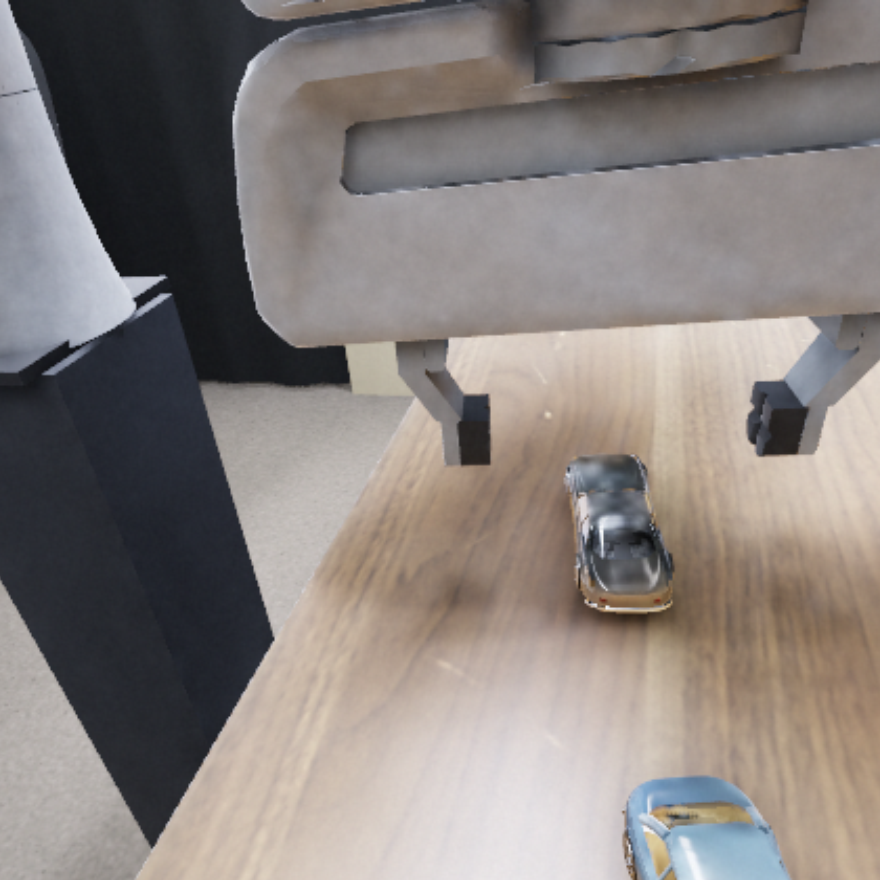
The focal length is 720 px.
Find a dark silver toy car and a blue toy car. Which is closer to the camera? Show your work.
Dark silver toy car: at (631, 533), depth ≈ 21.9 cm
Blue toy car: at (682, 832), depth ≈ 13.7 cm
Compare the depths: 13.7 < 21.9
Closer to the camera: blue toy car
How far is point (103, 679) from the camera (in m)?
0.626
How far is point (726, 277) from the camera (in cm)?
17.4
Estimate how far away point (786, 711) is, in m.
0.179
